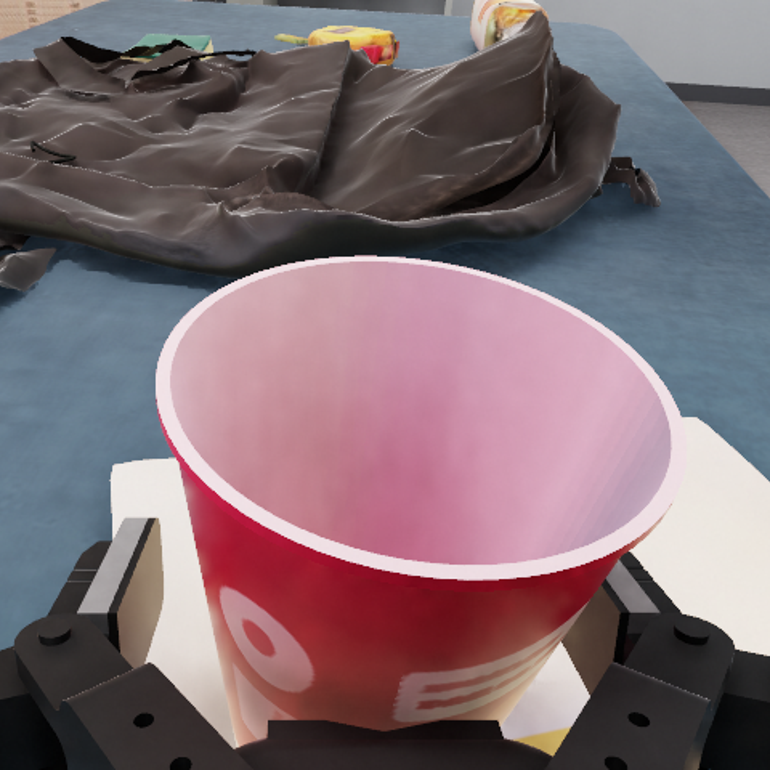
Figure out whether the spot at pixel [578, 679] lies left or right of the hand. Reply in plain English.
Right!
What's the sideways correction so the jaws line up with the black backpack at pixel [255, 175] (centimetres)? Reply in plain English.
3.6cm left, more or less.
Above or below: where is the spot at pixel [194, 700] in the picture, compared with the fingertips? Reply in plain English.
In the picture, the spot at pixel [194, 700] is below the fingertips.
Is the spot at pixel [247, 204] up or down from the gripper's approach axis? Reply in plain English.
You'd move up.
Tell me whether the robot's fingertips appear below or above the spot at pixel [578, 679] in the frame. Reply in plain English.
The robot's fingertips appear above the spot at pixel [578, 679] in the frame.
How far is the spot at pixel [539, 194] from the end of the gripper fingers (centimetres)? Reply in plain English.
Close to 29.9cm.
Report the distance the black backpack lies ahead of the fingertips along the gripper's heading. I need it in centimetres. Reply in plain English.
About 27.0cm along the axis.
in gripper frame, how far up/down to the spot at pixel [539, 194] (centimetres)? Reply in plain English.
Go 6.2cm up.
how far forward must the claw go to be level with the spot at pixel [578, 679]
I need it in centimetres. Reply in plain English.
Close to 0.5cm.
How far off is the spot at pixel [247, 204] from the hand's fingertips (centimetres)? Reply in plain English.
That's about 25.3cm.
